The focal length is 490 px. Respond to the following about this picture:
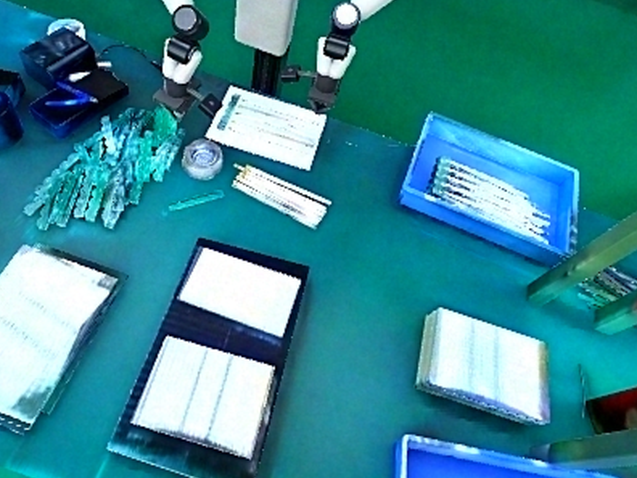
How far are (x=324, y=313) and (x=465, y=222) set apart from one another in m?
0.43

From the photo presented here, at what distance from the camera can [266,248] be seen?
116.0cm

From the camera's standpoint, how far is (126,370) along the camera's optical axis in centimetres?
99.6

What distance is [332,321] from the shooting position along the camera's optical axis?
1.12m

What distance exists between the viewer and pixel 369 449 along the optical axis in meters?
1.03

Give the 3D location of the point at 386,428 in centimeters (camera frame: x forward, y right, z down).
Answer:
(104.9, 13.2, 36.1)

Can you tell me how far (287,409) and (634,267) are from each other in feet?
3.23

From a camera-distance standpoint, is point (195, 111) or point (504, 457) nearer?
point (504, 457)

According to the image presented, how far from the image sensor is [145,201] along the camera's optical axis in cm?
115.0

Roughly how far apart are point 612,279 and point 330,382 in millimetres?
777

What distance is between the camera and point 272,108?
133.6 cm

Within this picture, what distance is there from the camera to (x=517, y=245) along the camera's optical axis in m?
1.26

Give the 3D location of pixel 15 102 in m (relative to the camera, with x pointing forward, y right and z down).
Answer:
(1.181, -0.773, -0.352)

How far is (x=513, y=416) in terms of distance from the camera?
1063 millimetres

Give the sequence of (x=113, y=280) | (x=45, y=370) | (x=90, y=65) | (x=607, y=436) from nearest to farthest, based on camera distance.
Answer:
(x=607, y=436)
(x=45, y=370)
(x=113, y=280)
(x=90, y=65)

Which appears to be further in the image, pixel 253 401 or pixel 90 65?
pixel 90 65

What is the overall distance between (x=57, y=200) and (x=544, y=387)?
3.674ft
